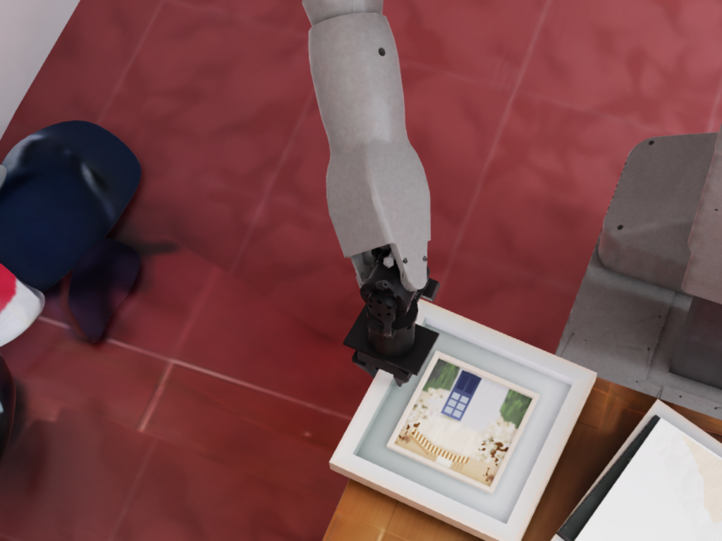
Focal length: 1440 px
Camera distance of pixel (x=463, y=489)?
Answer:
1.81 metres
Can you tell how far pixel (x=665, y=372) is from the camera?
Answer:
2.43 metres
What depth does the camera see pixel (x=346, y=470) at?
Answer:
1.81 metres
Kindly provide the distance between pixel (x=400, y=441) and pixel (x=381, y=492).
Answer:
0.07 metres
What's the as-the-crow-flies distance from pixel (x=494, y=408) to pixel (x=346, y=470)?
Answer:
0.21 metres
